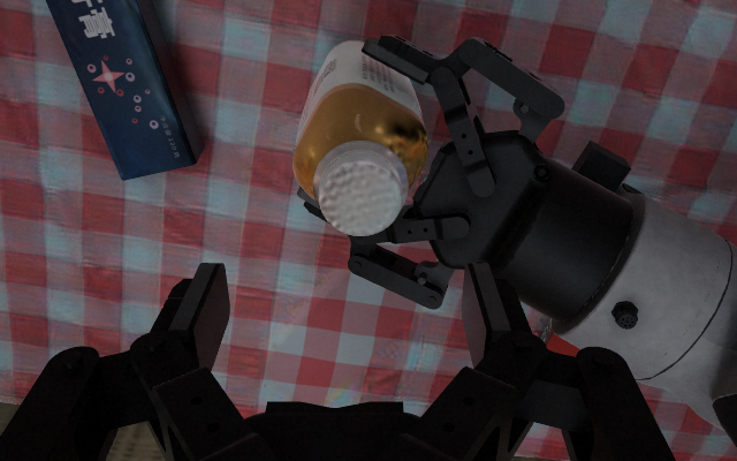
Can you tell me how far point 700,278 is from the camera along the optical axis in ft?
0.92

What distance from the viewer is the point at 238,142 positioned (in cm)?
43.3

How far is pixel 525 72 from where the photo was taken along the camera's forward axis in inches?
11.60

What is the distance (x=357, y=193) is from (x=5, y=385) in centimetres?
45.7

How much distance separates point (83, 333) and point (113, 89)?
0.23m

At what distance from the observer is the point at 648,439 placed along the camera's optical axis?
125mm

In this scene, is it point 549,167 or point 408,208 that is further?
point 408,208

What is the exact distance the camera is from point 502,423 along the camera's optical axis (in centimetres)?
13.2

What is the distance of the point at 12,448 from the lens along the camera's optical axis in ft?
0.40

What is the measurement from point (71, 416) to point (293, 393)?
1.407ft

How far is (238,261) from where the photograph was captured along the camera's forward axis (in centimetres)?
48.0

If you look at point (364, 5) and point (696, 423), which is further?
point (696, 423)

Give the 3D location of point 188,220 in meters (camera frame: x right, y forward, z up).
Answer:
(-0.139, 0.462, 0.008)

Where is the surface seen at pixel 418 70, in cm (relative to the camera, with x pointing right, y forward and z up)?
(2.5, 30.4, 8.1)

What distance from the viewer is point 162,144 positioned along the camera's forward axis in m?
0.39

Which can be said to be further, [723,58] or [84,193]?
[84,193]

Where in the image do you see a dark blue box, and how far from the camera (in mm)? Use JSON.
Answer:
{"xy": [121, 95], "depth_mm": 378}

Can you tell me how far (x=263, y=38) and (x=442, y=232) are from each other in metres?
0.19
